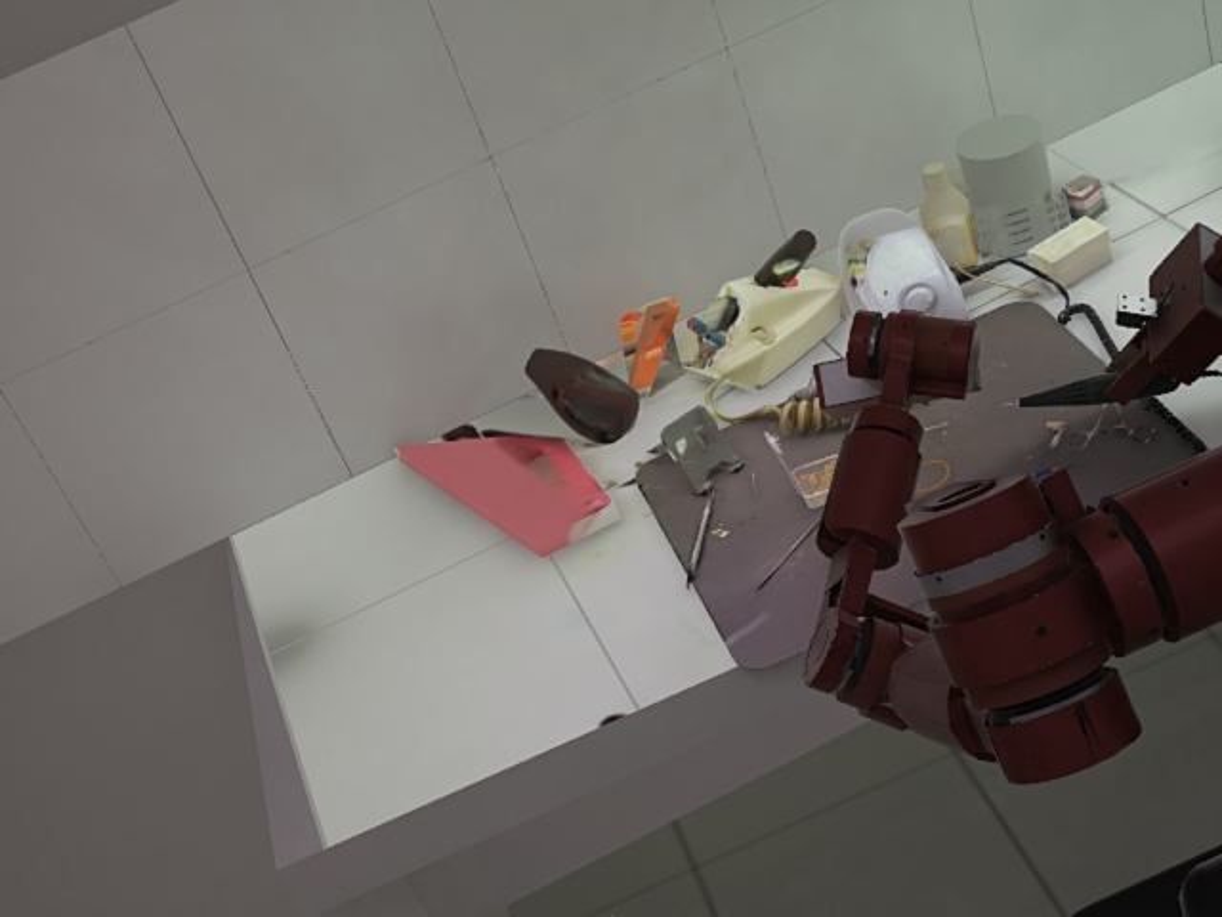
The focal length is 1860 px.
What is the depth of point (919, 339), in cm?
151.2
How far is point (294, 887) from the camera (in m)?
1.735
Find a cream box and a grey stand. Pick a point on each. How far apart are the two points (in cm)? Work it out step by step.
Cream box: at (1091, 255), depth ≈ 206.0 cm
Grey stand: at (697, 453), depth ≈ 197.8 cm
Offset across the image ≈ 49.3 cm
Depth offset = 206.0 - 197.8 = 8.2 cm
Total distance = √(offset across the image² + depth offset²) = √(49.3² + 8.2²) = 50.0 cm
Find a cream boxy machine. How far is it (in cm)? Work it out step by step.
Position in the image: (758, 337)
Edge pixels: (700, 372), (823, 271)
Span in the image = √((823 - 700)² + (372 - 271)²) = 159 px
Real span ≈ 18.8 cm
Distance = focal length × real span / span in the image = 1860 × 18.8 / 159 = 219.9 cm
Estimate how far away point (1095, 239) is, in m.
2.051
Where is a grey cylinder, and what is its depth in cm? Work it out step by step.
Position in the image: (1024, 205)
Edge pixels: (994, 117), (1023, 259)
Span in the image = √((1023 - 994)² + (259 - 117)²) = 145 px
Real span ≈ 16.5 cm
Distance = focal length × real span / span in the image = 1860 × 16.5 / 145 = 211.7 cm
